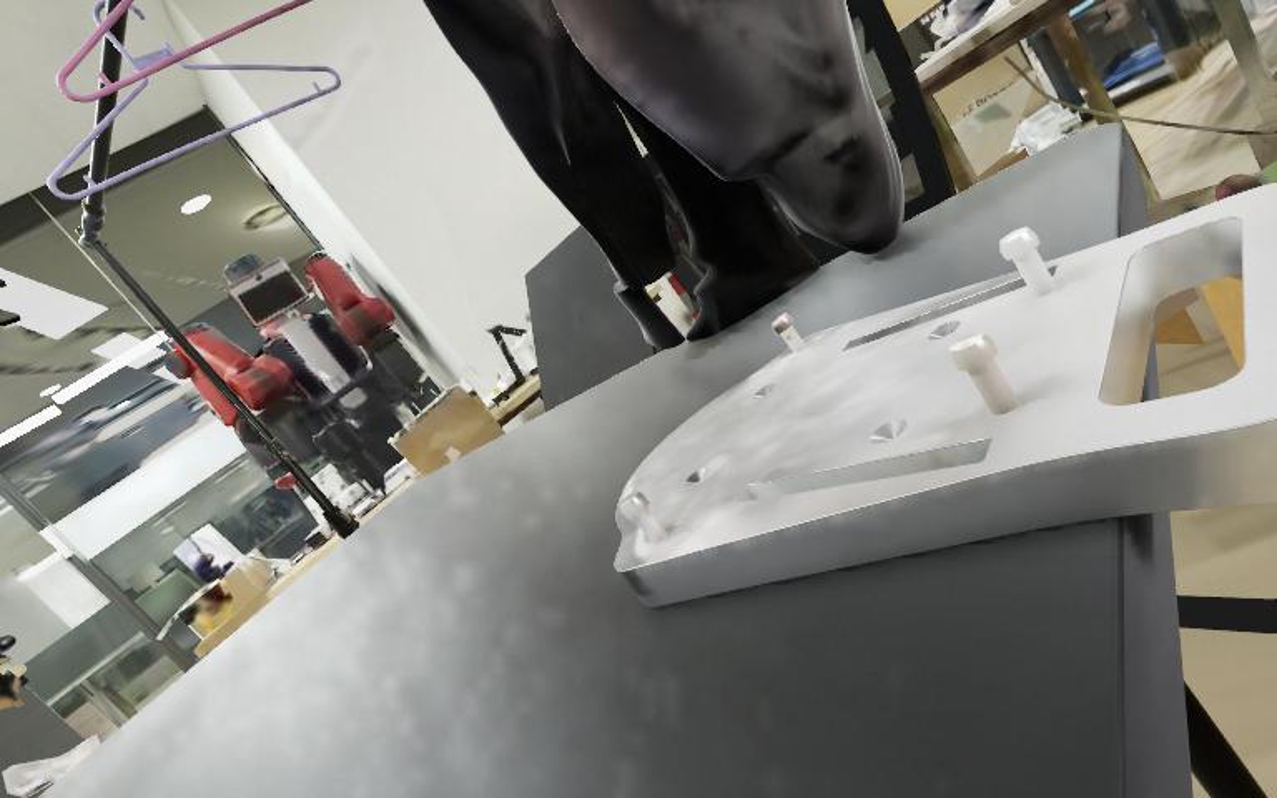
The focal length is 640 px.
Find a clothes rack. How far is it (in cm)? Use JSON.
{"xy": [88, 228], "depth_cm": 119.5}
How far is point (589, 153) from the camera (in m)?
0.532
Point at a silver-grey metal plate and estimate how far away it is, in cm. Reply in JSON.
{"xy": [1055, 448], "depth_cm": 15.7}
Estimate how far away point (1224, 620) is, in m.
0.788
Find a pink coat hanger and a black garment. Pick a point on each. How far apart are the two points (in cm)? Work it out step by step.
Pink coat hanger: pixel (72, 62), depth: about 63.3 cm
Black garment: pixel (750, 73), depth: about 43.2 cm
Difference across the image: about 64.9 cm
Depth difference = 63.3 - 43.2 = 20.1 cm
Straight-line distance = sqrt(difference across the image^2 + depth difference^2) = sqrt(64.9^2 + 20.1^2) = 67.9 cm
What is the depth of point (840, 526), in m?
0.195
